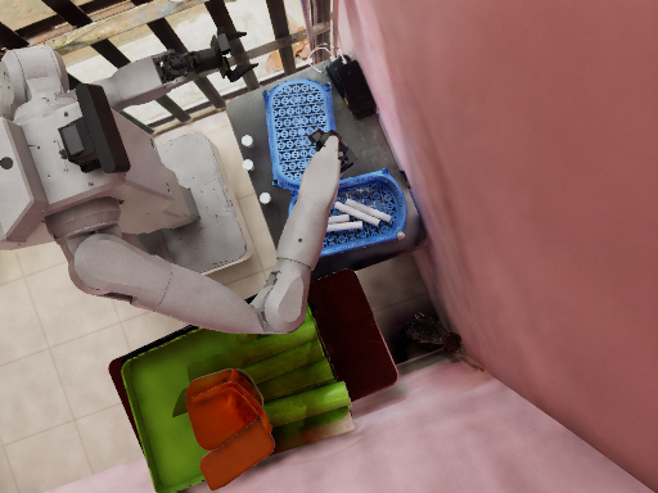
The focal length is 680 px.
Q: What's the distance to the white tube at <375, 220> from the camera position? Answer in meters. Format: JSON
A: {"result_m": 1.99}
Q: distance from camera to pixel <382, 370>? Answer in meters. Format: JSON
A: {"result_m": 2.00}
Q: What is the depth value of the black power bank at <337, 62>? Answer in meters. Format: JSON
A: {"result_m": 2.05}
